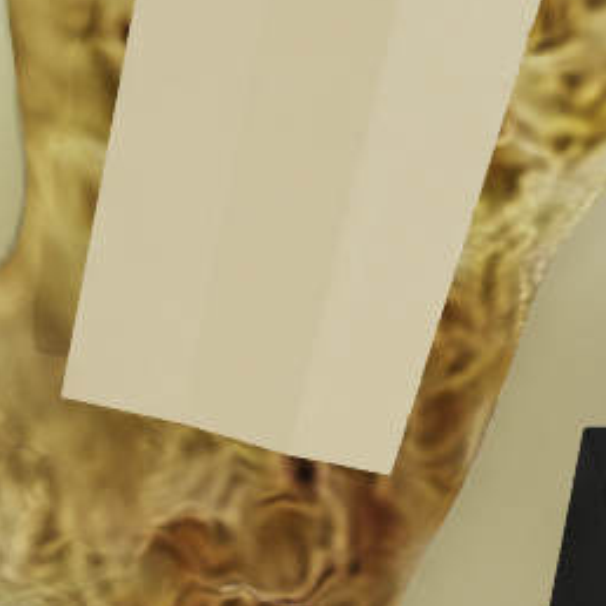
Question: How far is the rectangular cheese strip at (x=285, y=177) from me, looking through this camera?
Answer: 21.1 centimeters

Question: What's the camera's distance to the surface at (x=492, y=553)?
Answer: 25.1 centimeters

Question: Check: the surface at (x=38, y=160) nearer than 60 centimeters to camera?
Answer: yes

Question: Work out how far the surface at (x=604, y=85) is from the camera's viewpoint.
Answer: 20.7 centimeters

